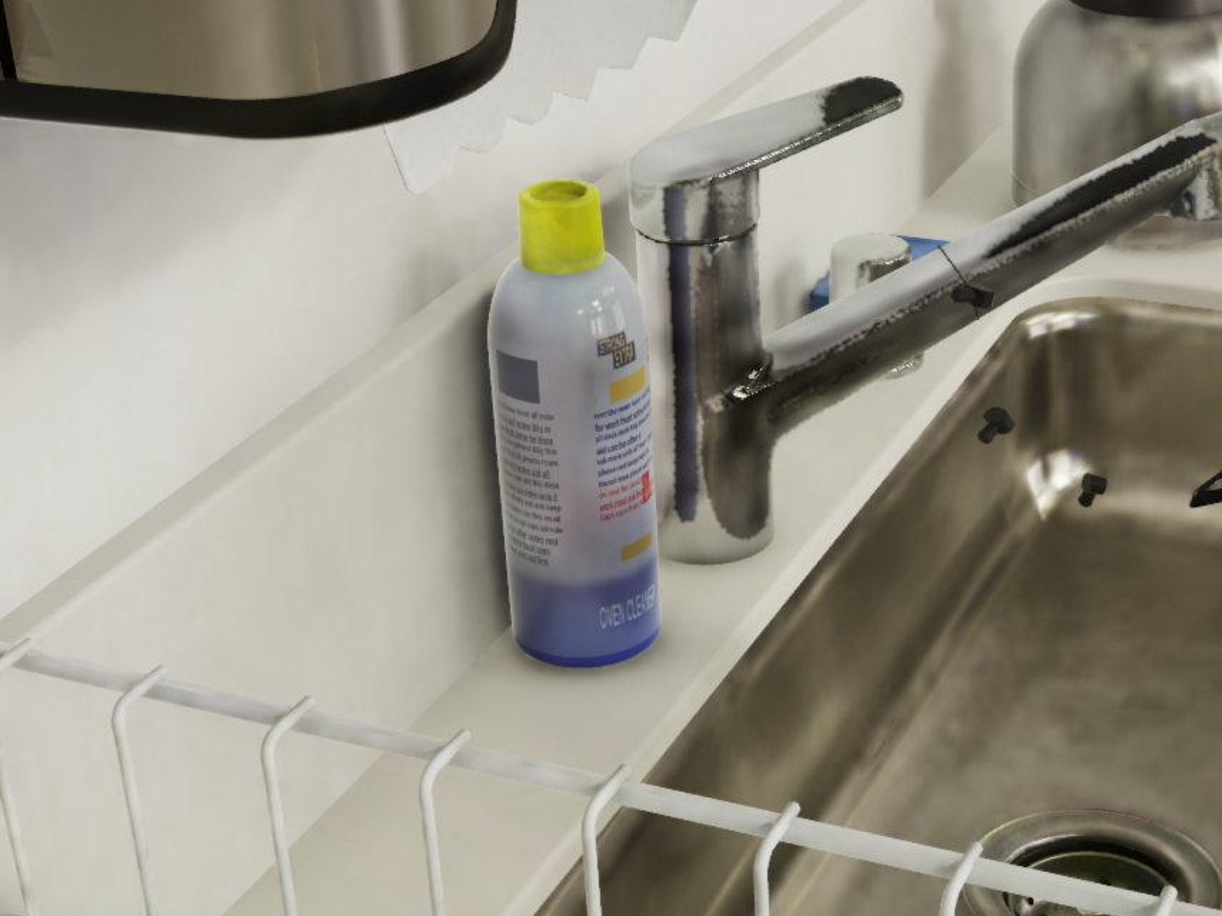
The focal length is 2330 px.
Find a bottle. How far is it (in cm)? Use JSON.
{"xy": [600, 529], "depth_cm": 93.4}
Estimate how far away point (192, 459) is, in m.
0.79
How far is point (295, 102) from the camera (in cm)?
48.4
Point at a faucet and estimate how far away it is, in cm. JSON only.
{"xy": [711, 390], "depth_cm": 100.5}
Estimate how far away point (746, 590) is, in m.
1.02
